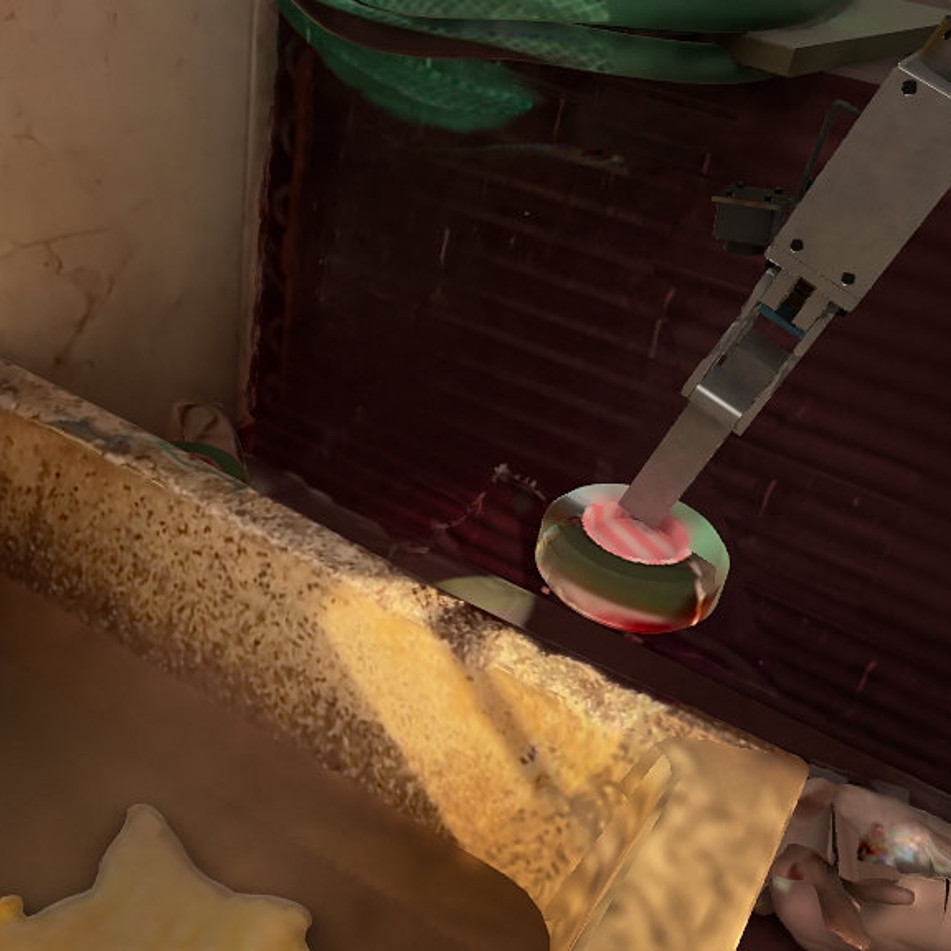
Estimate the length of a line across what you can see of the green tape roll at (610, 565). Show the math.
Real span: about 8.7 cm
Edges: (539, 532), (722, 587)
Apparent span = sqrt((722 - 539)^2 + (587 - 532)^2) = 191 px
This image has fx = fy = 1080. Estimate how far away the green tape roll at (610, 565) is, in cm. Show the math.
Depth = focal length * real span / apparent span = 1080 * 8.7 / 191 = 49.2 cm
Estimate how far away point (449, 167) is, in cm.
69.9
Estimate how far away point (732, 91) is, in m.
0.587
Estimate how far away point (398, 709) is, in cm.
51.1
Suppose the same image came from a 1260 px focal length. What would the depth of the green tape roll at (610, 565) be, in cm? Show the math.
Depth = focal length * real span / apparent span = 1260 * 8.7 / 191 = 57.4 cm
